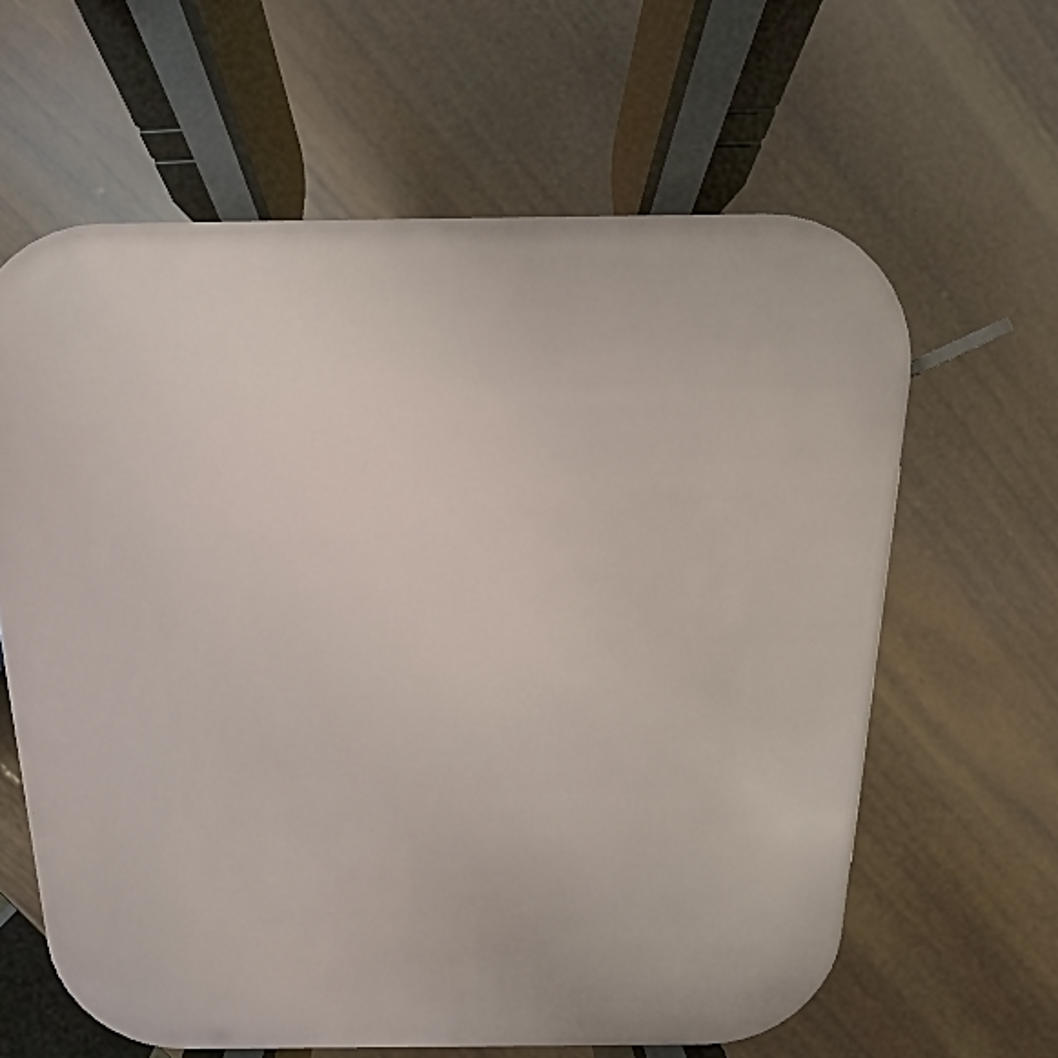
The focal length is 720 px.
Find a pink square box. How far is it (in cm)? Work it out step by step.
Location: (463, 585)
Edges: (0, 635), (881, 628)
Span in pixels = sqrt((881 - 0)^2 + (635 - 628)^2) = 881 px
Actual span ≈ 9.5 cm
Depth = focal length * actual span / span in pixels = 720 * 9.5 / 881 = 7.8 cm
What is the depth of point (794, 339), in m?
0.07
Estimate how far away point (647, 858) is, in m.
0.08
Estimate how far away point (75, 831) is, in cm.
8.2
